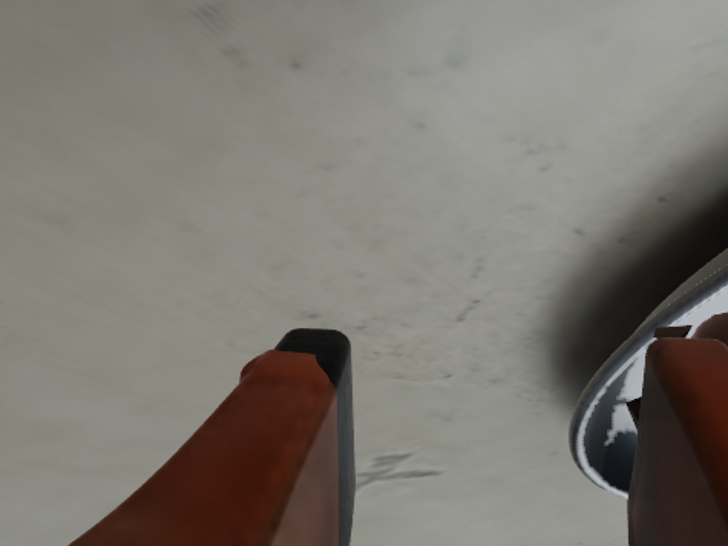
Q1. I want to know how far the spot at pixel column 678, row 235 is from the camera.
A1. roughly 0.250 meters

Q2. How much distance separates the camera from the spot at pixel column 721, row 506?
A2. roughly 0.091 meters

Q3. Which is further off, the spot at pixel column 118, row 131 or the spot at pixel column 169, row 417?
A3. the spot at pixel column 169, row 417

